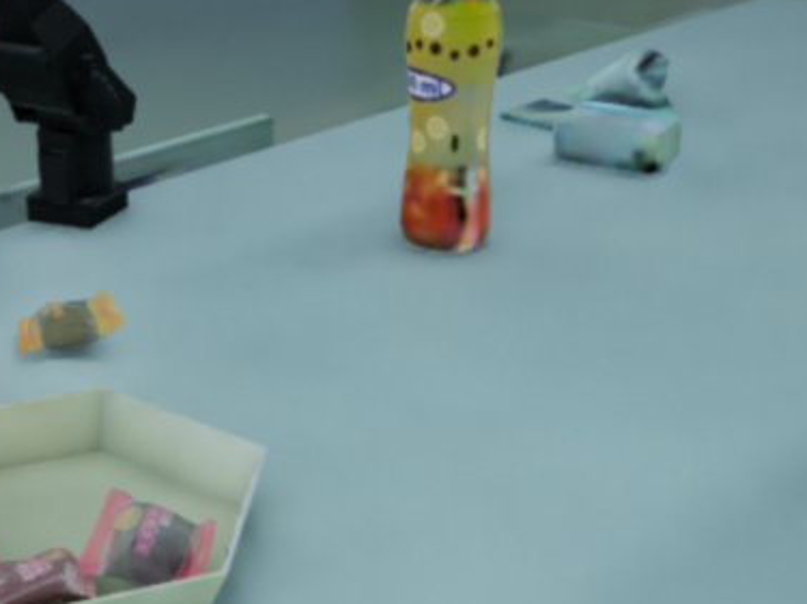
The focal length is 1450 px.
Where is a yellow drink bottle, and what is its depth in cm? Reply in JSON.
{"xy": [452, 130], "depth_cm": 103.5}
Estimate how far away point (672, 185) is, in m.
1.206
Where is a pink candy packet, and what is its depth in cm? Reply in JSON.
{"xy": [61, 570], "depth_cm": 63.5}
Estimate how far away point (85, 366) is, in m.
0.910
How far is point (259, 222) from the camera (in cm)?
115.2
